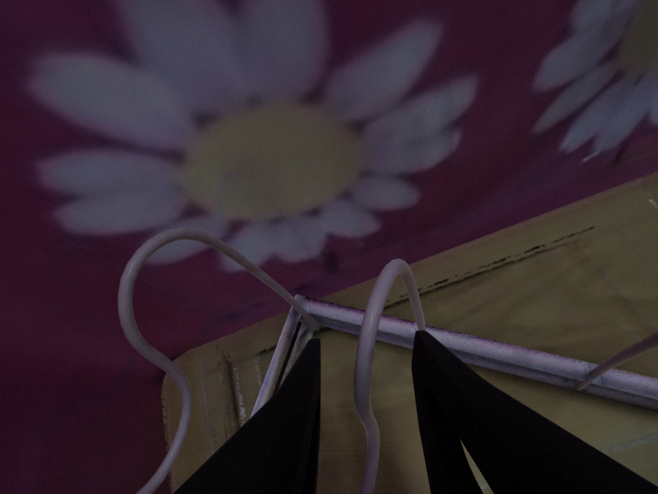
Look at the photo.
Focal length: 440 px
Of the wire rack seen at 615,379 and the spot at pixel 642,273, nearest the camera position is the wire rack seen at 615,379.
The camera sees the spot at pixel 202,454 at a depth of 32 cm.
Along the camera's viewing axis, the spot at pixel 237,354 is 34 cm out.
